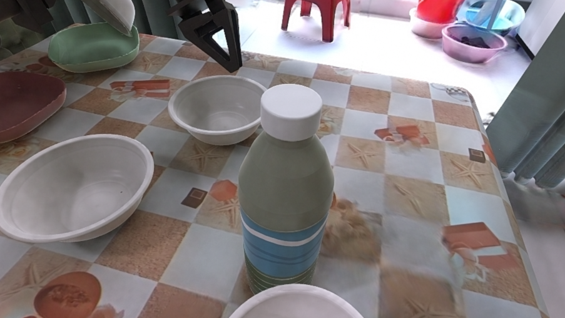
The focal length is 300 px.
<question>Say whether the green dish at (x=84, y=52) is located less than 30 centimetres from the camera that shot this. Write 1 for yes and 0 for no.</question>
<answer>0</answer>
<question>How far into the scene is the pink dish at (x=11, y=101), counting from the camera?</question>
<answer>45.0 centimetres</answer>
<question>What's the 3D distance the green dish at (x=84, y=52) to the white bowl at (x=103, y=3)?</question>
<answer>14.3 centimetres</answer>
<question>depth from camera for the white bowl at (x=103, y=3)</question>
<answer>45.6 centimetres</answer>
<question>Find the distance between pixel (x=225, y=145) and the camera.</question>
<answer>40.5 centimetres</answer>
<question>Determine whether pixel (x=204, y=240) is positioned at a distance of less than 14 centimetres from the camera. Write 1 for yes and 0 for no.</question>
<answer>0</answer>
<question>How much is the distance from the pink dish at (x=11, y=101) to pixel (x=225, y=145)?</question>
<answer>33.2 centimetres</answer>
